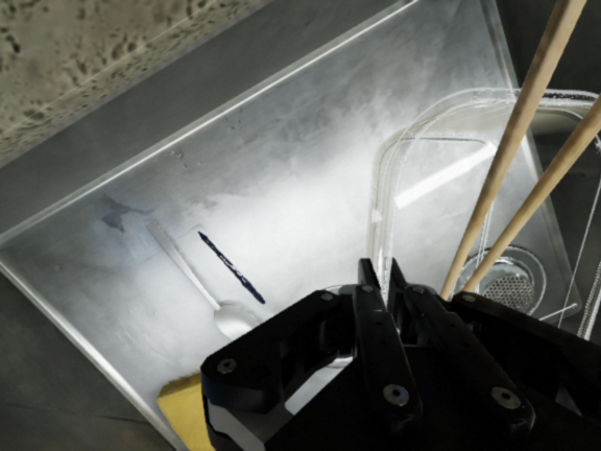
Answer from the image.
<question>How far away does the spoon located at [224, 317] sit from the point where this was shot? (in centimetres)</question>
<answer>34.4 centimetres</answer>
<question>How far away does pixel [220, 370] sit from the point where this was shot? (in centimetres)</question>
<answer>8.2 centimetres</answer>
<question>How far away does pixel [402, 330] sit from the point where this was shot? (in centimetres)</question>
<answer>12.4 centimetres</answer>
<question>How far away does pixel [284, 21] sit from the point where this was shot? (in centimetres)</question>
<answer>16.1 centimetres</answer>
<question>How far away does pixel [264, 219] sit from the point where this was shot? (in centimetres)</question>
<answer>31.1 centimetres</answer>
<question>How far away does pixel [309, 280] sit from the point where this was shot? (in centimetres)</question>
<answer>33.7 centimetres</answer>
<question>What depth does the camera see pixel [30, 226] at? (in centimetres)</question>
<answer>30.8 centimetres</answer>
